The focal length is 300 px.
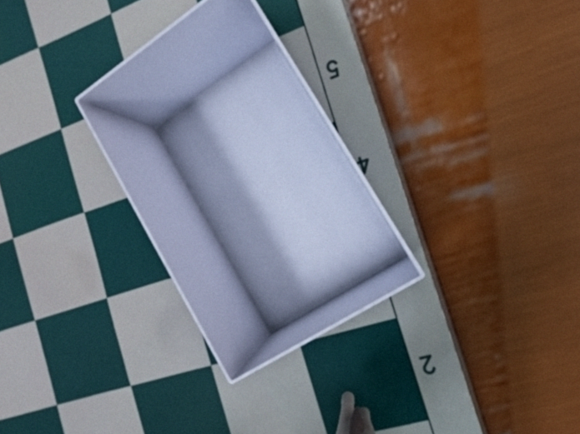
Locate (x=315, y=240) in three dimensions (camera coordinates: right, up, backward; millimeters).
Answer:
(17, -13, -166)

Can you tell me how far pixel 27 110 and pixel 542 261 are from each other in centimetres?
32.8

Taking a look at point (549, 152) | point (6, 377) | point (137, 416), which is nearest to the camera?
point (549, 152)

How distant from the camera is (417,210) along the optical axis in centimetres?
15.3

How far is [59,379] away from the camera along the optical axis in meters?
0.22

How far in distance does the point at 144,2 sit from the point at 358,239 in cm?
19.7

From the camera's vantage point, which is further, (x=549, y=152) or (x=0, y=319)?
(x=0, y=319)

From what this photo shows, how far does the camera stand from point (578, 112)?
5.03 inches

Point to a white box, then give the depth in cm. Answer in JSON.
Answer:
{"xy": [269, 288], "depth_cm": 17.5}

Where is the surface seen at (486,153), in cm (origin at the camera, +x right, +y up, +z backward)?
(10.5, 3.4, -14.2)

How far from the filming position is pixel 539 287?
0.444 ft

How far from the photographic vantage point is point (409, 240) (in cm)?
15.3

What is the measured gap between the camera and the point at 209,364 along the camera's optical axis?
0.626 feet

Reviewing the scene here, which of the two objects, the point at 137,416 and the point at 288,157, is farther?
the point at 137,416

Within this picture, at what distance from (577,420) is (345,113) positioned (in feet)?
0.66

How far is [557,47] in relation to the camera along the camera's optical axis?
5.11 inches

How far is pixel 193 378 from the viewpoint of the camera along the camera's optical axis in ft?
0.64

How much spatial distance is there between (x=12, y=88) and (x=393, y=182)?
25.9 centimetres
